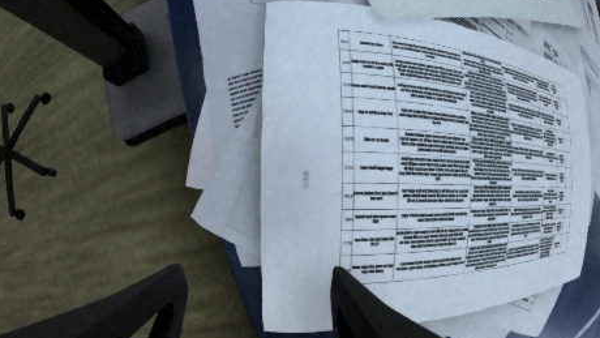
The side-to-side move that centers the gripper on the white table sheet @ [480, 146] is 14.3 cm right.
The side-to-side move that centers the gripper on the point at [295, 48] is 1.6 cm right.
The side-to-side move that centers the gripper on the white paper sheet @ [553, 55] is 28.1 cm right.
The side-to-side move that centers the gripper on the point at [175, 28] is 6.9 cm left.
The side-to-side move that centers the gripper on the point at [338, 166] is 4.0 cm right.
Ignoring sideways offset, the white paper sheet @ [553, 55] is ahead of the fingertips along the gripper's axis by 12.3 cm.
